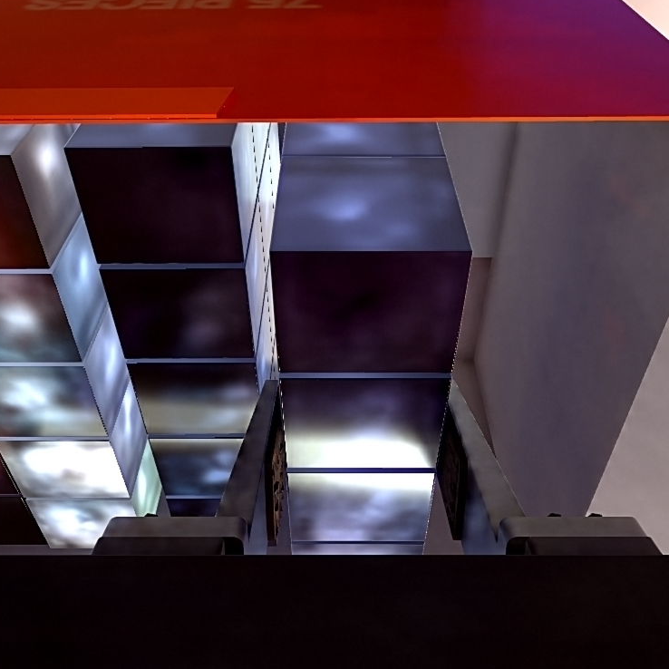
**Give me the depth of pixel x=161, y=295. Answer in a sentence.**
Relative to the camera, pixel x=161, y=295 sits at a depth of 0.201 m.

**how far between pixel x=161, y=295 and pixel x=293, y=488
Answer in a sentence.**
Taking depth into account, pixel x=161, y=295 and pixel x=293, y=488 are 0.070 m apart.

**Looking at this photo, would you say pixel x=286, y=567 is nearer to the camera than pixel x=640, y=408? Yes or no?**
yes

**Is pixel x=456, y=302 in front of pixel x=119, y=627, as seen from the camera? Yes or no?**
no

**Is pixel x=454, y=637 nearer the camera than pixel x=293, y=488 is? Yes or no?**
yes

